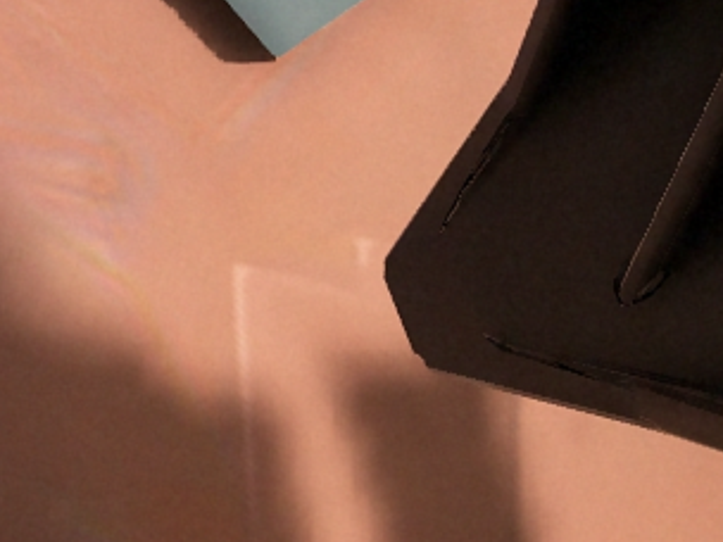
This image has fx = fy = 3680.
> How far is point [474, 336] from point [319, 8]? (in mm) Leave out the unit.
129
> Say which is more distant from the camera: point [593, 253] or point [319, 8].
point [319, 8]
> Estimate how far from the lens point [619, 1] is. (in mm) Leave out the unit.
309
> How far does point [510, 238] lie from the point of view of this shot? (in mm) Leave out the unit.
323
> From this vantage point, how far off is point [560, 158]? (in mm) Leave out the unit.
317
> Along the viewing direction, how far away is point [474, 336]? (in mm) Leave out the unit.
326
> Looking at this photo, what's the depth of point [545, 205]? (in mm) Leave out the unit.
319
